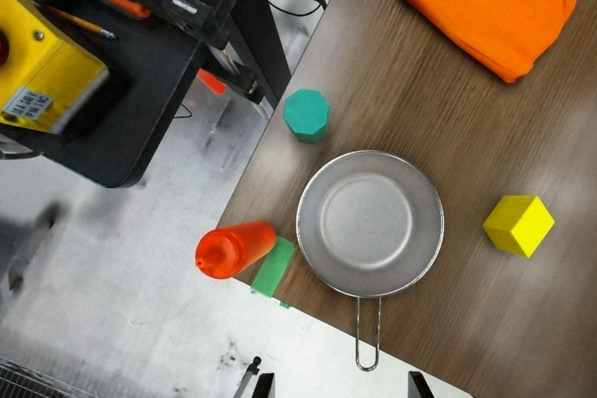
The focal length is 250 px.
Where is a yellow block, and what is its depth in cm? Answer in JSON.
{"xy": [511, 232], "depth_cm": 21.4}
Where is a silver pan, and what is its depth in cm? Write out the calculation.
Pixel: (380, 194)
Edges: (322, 280), (443, 220)
Apparent size = √((443 - 322)² + (280 - 220)²) = 135 px
True size ≈ 12.5 cm
Depth = focal length · true size / apparent size = 250 · 12.5 / 135 = 23.1 cm
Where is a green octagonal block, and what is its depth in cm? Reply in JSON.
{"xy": [309, 122], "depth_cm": 20.9}
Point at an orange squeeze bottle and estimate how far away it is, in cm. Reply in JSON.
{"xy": [232, 244], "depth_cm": 15.8}
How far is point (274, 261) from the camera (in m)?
0.251
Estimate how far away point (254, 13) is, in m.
0.393
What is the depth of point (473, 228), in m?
0.254
